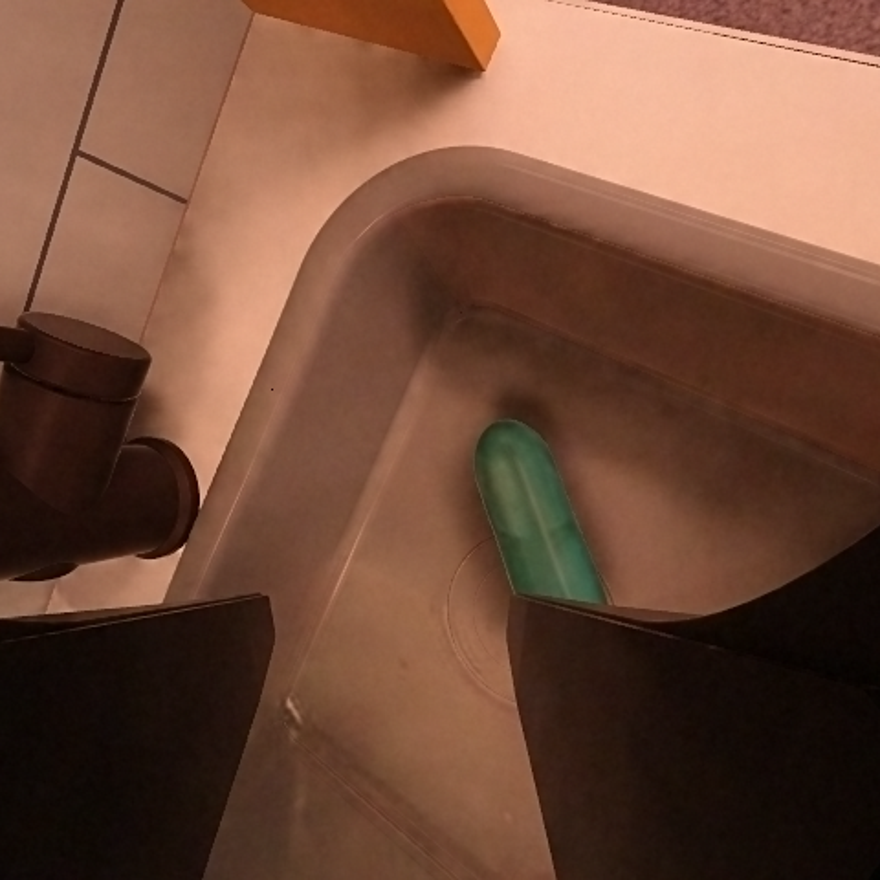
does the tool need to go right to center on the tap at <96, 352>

No.

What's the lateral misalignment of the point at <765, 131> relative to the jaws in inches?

2.9 inches right.

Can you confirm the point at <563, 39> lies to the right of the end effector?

Yes.

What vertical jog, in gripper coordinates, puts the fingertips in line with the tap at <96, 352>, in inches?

1.4 inches up.

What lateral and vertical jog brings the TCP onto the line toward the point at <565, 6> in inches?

1.5 inches right, then 4.0 inches up.

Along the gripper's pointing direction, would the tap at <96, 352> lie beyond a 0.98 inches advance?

Yes.

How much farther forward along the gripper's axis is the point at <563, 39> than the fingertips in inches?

3.1 inches.

